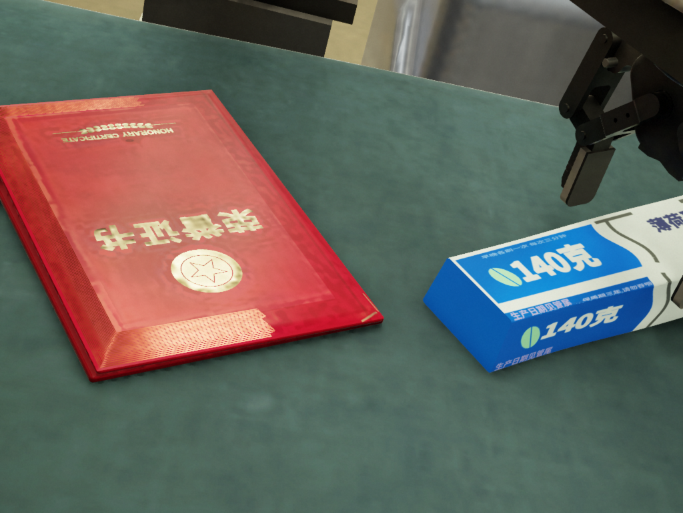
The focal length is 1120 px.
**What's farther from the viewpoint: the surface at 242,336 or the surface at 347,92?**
the surface at 347,92

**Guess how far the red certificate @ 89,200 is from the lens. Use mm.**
588 mm

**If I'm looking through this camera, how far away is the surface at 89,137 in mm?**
632 mm

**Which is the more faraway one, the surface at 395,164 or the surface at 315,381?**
the surface at 395,164

